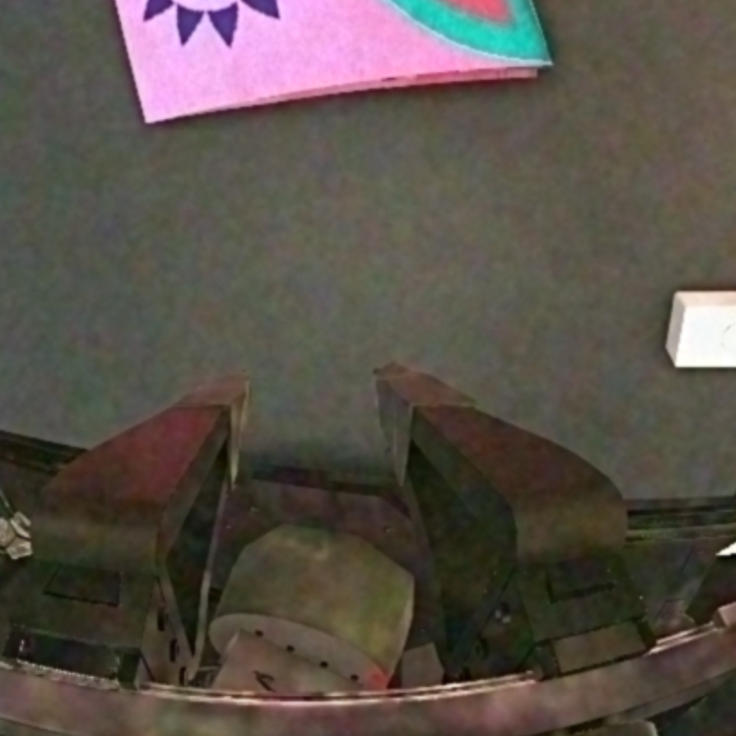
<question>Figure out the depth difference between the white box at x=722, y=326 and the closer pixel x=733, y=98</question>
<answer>About 1.7 in.</answer>
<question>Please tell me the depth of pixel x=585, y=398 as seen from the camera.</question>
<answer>About 12.2 in.</answer>
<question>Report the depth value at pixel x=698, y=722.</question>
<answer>About 2.6 in.</answer>
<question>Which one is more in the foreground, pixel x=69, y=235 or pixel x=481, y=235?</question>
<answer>Pixel x=481, y=235.</answer>
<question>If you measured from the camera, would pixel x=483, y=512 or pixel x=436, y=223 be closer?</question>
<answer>Pixel x=483, y=512.</answer>
